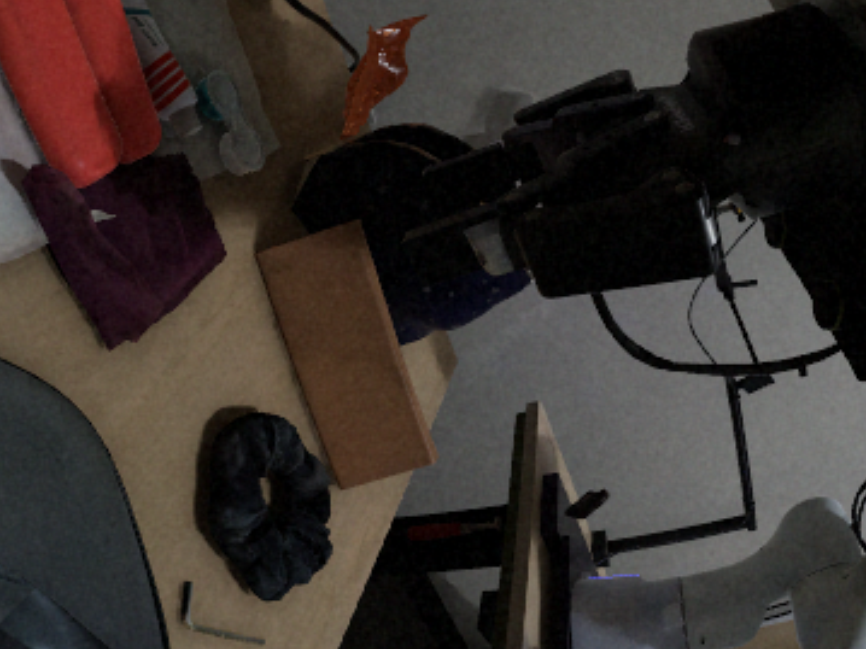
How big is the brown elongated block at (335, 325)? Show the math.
Actual size ≈ 15.9 cm
Edges: (306, 236), (387, 477)
Apparent size = √((387 - 306)² + (477 - 236)²) = 254 px
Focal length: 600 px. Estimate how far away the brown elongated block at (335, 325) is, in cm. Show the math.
Distance from the camera = focal length · actual size / apparent size = 600 · 15.9 / 254 = 37.6 cm
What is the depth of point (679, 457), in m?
1.52
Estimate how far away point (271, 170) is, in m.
0.39
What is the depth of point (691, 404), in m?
1.45
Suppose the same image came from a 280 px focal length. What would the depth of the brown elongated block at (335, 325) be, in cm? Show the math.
Distance from the camera = focal length · actual size / apparent size = 280 · 15.9 / 254 = 17.5 cm
